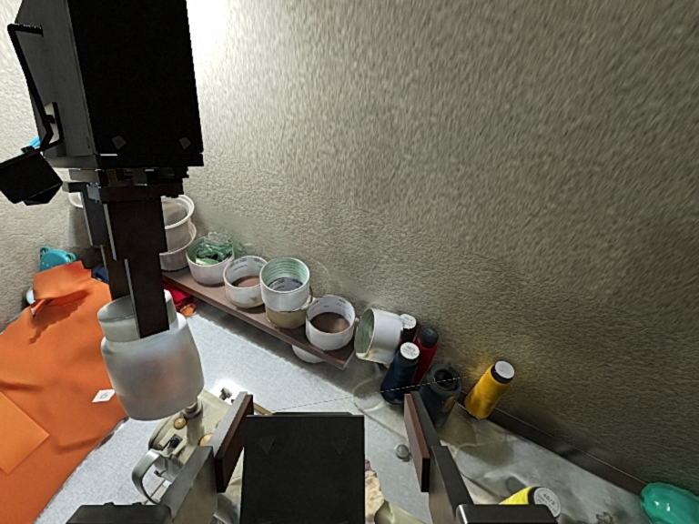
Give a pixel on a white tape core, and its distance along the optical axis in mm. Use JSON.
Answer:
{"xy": [378, 329], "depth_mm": 580}

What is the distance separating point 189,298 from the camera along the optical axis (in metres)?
0.73

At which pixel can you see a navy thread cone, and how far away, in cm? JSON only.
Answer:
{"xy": [407, 354], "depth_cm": 57.0}

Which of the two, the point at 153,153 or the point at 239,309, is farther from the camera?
the point at 239,309

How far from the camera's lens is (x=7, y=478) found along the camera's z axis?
1.675 ft

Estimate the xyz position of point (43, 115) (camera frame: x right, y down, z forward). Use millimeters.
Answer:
(-143, -68, 177)

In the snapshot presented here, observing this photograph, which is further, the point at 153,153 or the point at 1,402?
the point at 1,402

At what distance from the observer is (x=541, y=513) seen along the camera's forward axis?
104 mm

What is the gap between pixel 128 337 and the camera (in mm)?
220

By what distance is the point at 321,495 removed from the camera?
0.08 meters

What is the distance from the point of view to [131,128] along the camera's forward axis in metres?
0.16

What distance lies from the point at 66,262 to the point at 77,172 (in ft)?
1.94

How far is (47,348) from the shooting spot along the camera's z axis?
63.5cm

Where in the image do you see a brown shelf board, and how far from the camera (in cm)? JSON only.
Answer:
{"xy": [212, 291], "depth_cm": 69.6}

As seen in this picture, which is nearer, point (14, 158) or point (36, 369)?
point (14, 158)

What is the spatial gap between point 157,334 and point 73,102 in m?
0.13

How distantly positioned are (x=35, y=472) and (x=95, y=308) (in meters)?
0.25

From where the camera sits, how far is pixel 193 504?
122mm

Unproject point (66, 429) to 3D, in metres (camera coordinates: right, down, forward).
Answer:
(-0.413, 0.245, 0.555)

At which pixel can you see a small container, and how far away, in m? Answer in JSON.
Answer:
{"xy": [152, 368], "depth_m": 0.225}

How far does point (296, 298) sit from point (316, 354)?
4.07 inches
